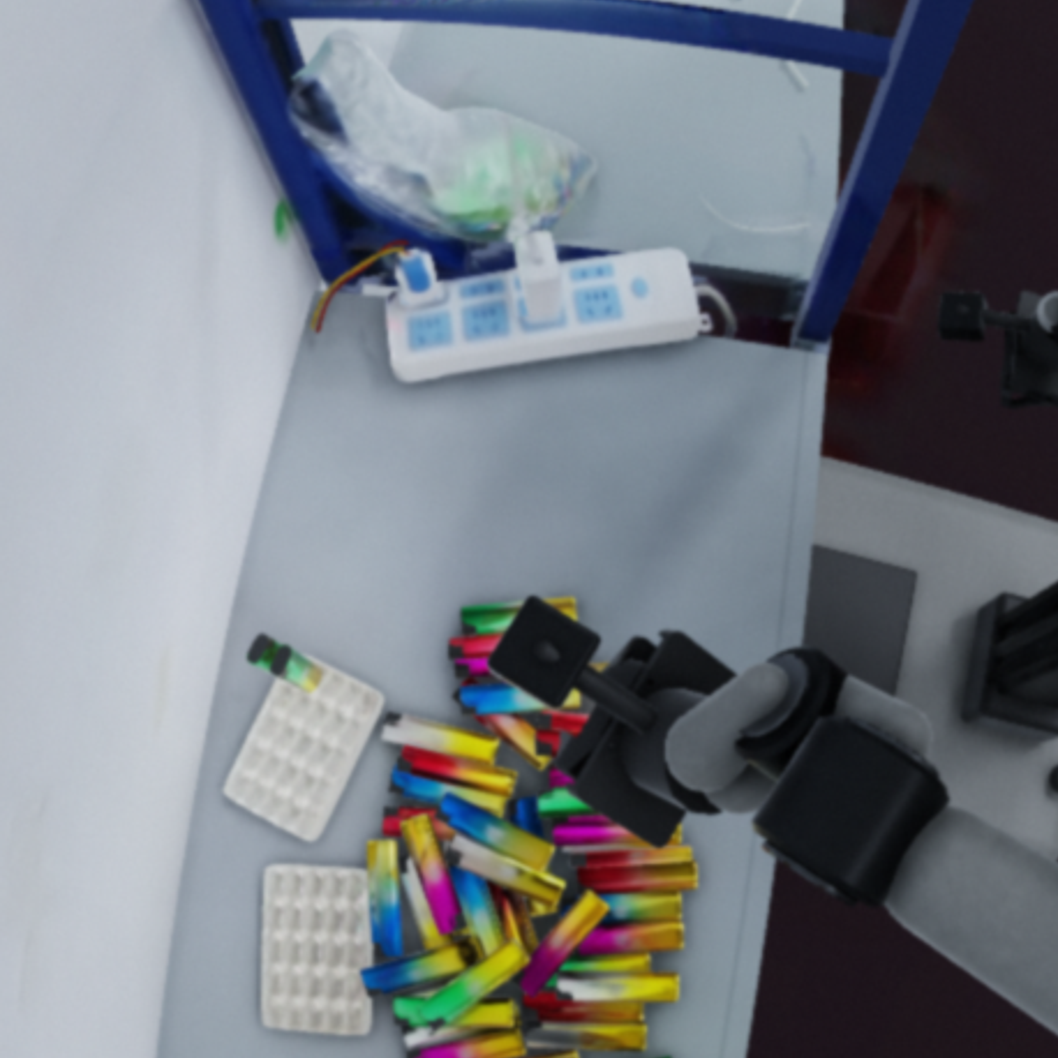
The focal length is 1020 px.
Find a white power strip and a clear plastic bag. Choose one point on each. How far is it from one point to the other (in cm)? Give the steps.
White power strip: at (451, 326), depth ≈ 73.8 cm
Clear plastic bag: at (481, 169), depth ≈ 69.7 cm
Difference in the image plane ≈ 11.3 cm
Depth difference = 73.8 − 69.7 = 4.1 cm
Straight-line distance = √(difference in the image plane² + depth difference²) = √(11.3² + 4.1²) = 12.0 cm
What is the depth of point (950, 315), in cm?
86.3
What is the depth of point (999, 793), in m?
1.22
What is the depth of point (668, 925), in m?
0.66
